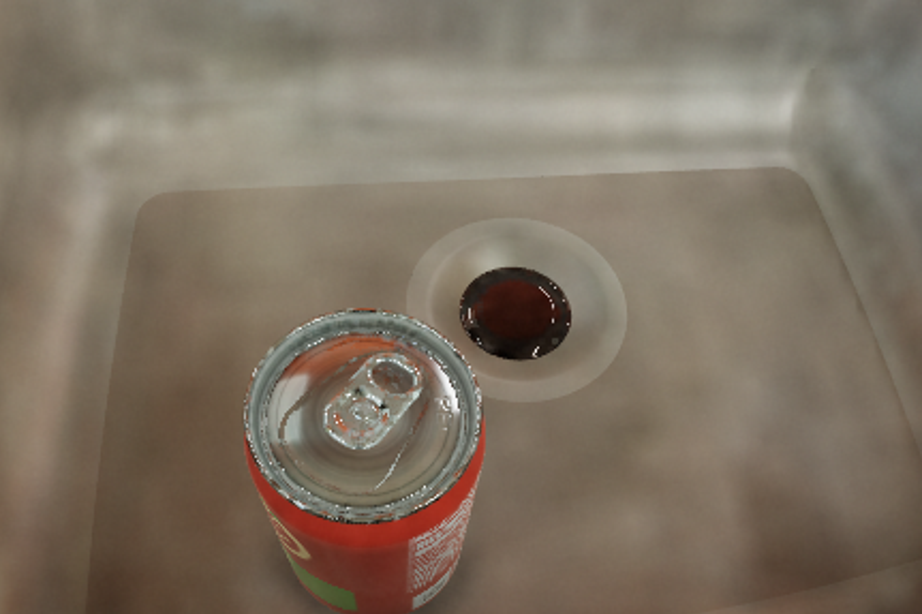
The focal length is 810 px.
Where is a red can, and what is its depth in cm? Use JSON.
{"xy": [366, 456], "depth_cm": 17.2}
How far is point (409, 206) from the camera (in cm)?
35.4
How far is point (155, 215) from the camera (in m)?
0.35
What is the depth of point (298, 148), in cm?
36.7
